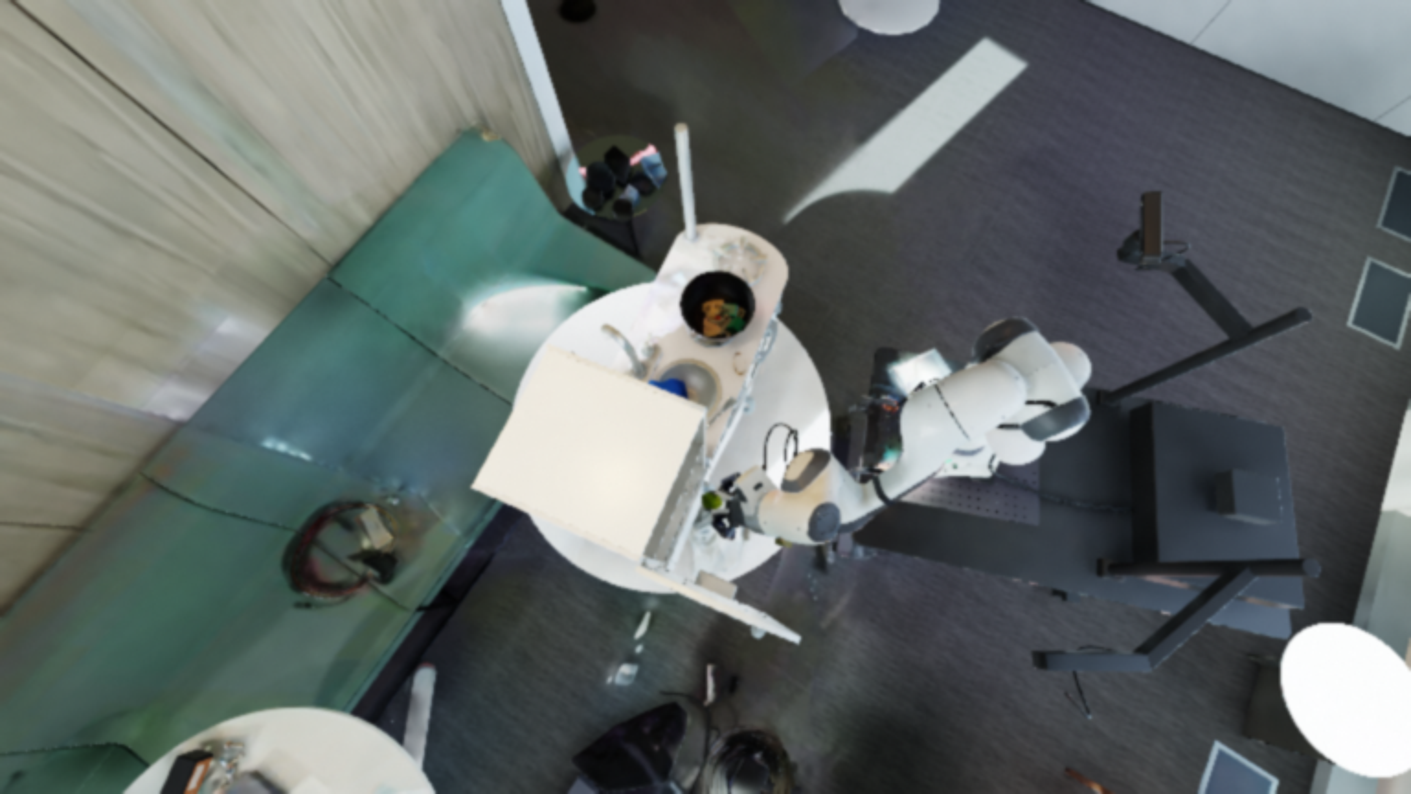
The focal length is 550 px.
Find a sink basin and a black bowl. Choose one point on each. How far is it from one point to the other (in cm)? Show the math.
Sink basin: pixel (693, 372), depth ≈ 132.2 cm
Black bowl: pixel (737, 293), depth ≈ 129.7 cm
Gap in the image plane ≈ 21.3 cm
Depth gap = 132.2 - 129.7 = 2.5 cm
Distance = sqrt(gap in the image plane^2 + depth gap^2) = sqrt(21.3^2 + 2.5^2) = 21.4 cm
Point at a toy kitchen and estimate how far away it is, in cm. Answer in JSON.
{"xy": [568, 419], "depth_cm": 86.3}
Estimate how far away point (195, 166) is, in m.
1.344
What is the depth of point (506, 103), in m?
2.098
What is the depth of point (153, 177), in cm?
128.4
